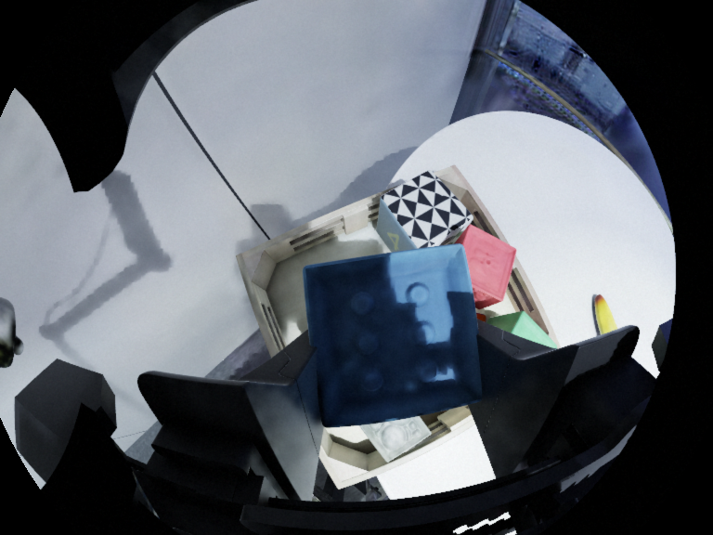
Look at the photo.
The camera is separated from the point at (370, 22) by 40.3 cm.
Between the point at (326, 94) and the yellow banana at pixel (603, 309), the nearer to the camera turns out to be the yellow banana at pixel (603, 309).
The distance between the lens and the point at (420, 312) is 8.4 cm.
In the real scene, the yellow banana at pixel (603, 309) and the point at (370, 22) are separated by 70.0 cm, point to point.
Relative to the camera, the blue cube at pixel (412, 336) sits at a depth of 8.1 cm.
